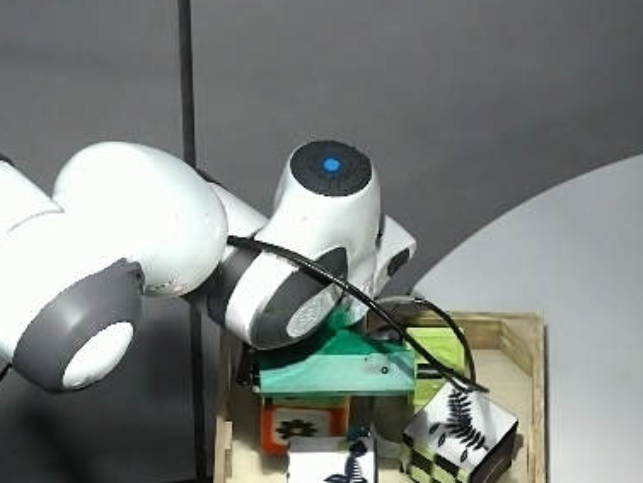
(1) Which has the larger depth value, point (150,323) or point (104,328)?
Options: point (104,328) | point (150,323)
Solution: point (150,323)
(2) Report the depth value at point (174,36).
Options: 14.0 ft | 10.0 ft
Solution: 14.0 ft
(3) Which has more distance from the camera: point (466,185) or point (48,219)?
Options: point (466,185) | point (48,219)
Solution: point (466,185)
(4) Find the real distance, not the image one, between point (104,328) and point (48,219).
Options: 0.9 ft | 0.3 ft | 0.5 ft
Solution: 0.3 ft
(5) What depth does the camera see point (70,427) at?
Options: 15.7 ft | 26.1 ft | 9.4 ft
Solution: 15.7 ft
